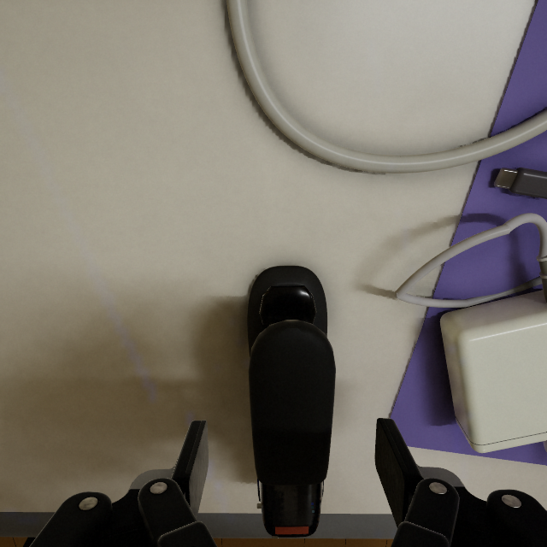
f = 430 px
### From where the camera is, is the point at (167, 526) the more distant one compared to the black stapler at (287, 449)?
No.

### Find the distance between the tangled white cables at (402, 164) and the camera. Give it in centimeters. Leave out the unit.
17.3

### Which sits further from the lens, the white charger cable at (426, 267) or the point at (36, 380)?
point at (36, 380)

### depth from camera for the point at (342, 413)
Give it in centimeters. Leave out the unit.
23.4

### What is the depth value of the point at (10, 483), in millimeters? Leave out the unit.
253

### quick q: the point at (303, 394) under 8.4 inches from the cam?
Yes.

